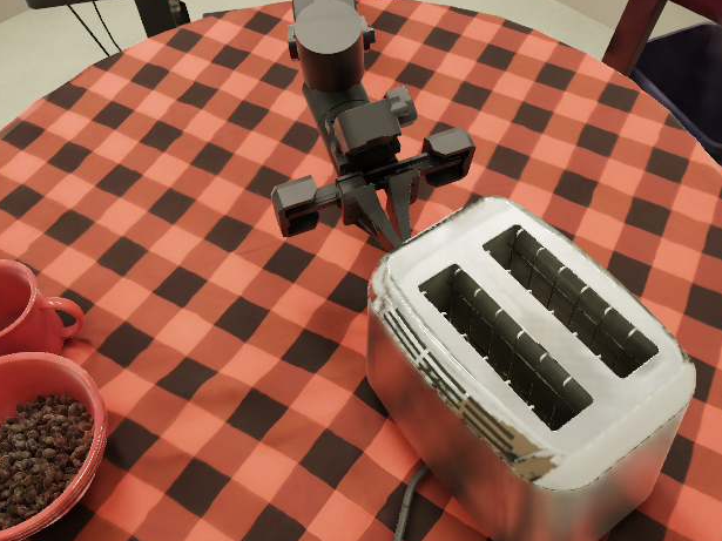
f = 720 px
depth from camera for the power cord located at (402, 526)
a) 58.2 cm
b) 28.7 cm
Answer: a
how far away is the red bowl located at (63, 378) from the camera in this shot
a) 94.9 cm
b) 42.3 cm
c) 142.1 cm
d) 63.3 cm
Answer: d
Say the depth of the silver toaster located at (564, 386).
a) 13.5 cm
b) 31.0 cm
c) 20.5 cm
d) 47.1 cm
Answer: d
What is the depth value of the surface at (188, 366)?
a) 68.7 cm
b) 17.7 cm
c) 34.9 cm
Answer: a
Please report the distance between the lens and the surface at (264, 202).
a) 80.5 cm
b) 170.6 cm
Answer: a
Between the surface at (200, 367) and the surface at (596, 324), what's closest to the camera?
a) the surface at (200, 367)
b) the surface at (596, 324)
Answer: b
Estimate how far from the lens the surface at (406, 531) is.
a) 58.5 cm
b) 19.8 cm
c) 34.0 cm
Answer: a
